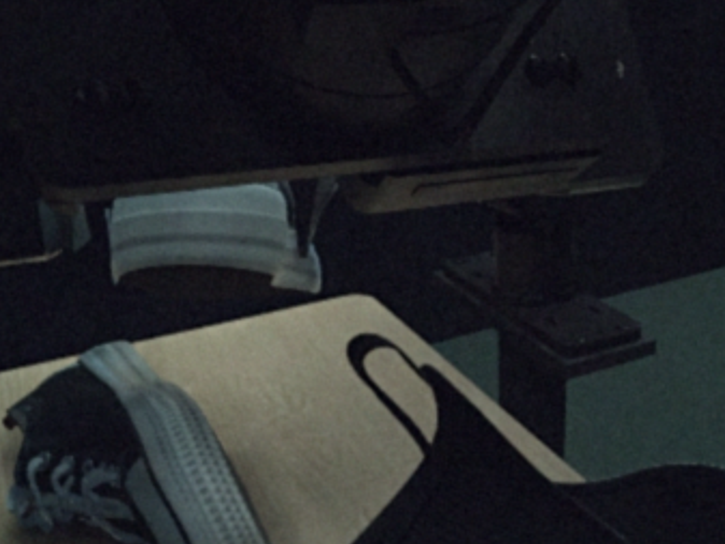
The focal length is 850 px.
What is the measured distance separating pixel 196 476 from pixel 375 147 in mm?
270

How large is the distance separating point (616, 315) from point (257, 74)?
543mm

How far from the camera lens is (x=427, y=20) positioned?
10.7 centimetres

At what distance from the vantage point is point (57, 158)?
129 millimetres

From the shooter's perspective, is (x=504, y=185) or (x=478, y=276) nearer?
(x=504, y=185)

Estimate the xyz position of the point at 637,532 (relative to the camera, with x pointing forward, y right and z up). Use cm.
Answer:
(21.6, 7.3, -6.9)

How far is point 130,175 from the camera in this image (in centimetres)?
13.1

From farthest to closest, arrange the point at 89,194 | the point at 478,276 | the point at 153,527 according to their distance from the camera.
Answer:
the point at 478,276 > the point at 153,527 > the point at 89,194

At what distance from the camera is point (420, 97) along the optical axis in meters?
0.11

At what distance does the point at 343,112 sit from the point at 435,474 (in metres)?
0.07

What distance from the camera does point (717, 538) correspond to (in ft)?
0.71

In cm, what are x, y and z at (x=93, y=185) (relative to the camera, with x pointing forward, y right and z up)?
(12.9, -3.9, 1.2)

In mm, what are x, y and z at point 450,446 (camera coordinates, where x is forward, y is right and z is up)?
(156, 17, -32)

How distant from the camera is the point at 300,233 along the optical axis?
0.41 metres

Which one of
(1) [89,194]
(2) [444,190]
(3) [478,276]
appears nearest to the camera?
(1) [89,194]

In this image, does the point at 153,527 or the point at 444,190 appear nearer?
the point at 444,190

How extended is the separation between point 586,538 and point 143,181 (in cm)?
9.9

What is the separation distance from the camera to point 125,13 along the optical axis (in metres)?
0.14

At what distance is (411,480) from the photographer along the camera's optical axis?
0.16 meters

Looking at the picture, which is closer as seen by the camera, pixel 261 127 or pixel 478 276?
pixel 261 127

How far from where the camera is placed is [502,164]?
153mm

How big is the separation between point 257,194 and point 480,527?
182 mm
